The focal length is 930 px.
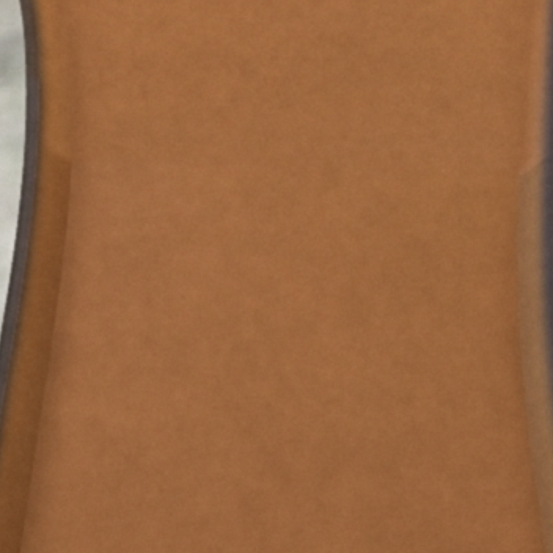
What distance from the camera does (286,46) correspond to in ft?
0.371

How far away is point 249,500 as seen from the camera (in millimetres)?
88

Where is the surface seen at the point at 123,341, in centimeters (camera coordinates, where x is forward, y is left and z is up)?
(9.5, 1.6, -0.7)

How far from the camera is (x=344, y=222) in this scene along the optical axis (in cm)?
10.2

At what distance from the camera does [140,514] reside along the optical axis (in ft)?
0.286

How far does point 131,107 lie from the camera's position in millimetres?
108

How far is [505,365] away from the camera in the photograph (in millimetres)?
94

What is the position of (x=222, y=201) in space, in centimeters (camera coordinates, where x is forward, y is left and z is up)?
(10.3, 0.6, 0.8)

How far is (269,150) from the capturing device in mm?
106

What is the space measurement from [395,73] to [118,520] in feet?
0.198

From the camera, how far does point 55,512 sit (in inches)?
3.43

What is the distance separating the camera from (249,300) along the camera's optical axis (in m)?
0.098

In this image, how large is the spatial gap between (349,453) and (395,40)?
0.170 ft

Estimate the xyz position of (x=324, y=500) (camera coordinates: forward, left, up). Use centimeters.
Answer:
(8.8, -0.5, -2.1)
